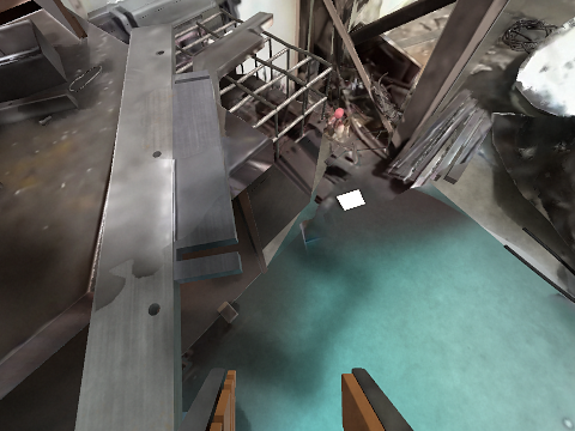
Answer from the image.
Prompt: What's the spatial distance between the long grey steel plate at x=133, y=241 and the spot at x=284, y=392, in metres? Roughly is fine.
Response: 0.81m.

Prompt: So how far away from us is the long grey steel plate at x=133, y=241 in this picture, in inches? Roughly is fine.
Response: 8in.

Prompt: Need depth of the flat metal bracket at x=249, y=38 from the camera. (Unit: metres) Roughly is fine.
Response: 0.57m.

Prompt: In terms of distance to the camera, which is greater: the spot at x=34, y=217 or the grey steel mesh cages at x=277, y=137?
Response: The grey steel mesh cages at x=277, y=137.

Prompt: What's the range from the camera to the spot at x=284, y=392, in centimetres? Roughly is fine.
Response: 78cm.

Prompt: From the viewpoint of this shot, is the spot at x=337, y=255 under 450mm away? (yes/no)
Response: No.

